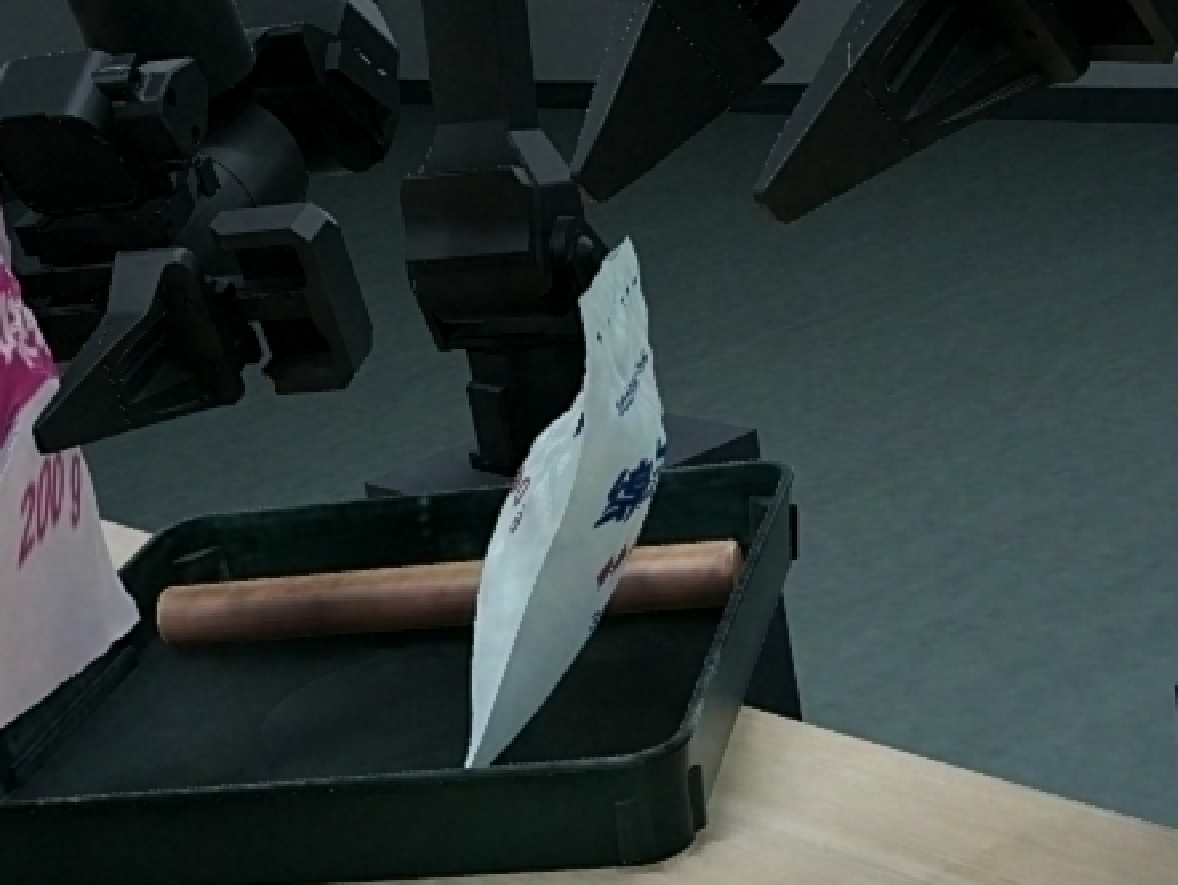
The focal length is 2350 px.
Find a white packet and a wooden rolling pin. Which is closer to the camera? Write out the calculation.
White packet: at (566, 537), depth ≈ 74.5 cm
Wooden rolling pin: at (187, 622), depth ≈ 95.3 cm
Comparison: 74.5 < 95.3
Closer: white packet
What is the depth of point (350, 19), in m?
0.927
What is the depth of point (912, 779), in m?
0.759
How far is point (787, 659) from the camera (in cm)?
118.5
